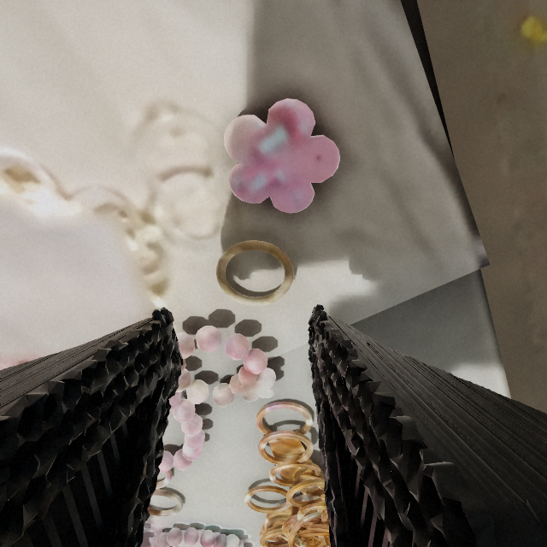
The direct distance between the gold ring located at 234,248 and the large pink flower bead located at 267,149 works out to 0.031m.
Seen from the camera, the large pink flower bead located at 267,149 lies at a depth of 0.098m.
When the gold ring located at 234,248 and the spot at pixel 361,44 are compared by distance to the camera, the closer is the spot at pixel 361,44.
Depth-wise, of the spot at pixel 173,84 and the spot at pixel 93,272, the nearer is the spot at pixel 173,84.
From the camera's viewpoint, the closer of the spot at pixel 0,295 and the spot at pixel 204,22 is the spot at pixel 204,22.
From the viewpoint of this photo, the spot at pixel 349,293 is 0.131m away.
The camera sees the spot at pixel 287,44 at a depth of 0.092m.
